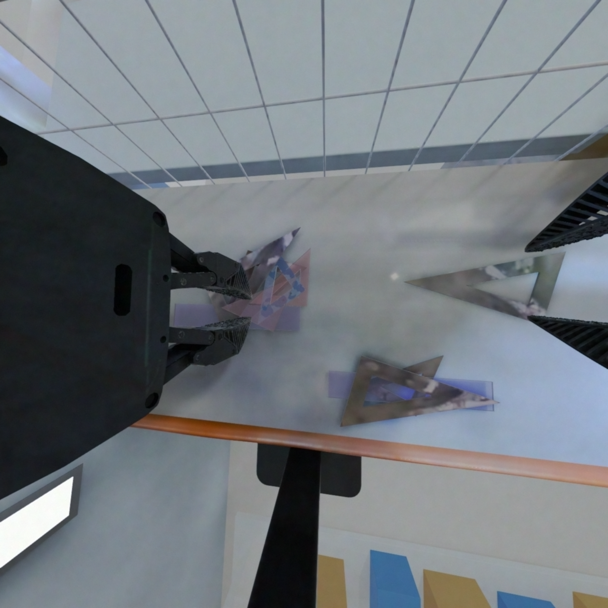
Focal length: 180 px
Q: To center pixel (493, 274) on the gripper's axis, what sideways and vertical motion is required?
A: 26.3cm right, then 3.5cm up
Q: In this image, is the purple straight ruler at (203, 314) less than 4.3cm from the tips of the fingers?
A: nope
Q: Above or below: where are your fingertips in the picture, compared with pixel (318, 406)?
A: above
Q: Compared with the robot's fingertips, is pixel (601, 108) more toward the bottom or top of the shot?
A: top
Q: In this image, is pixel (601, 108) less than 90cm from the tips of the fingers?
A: yep
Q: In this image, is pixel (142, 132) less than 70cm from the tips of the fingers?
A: yep
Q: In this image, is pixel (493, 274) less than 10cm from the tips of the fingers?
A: nope
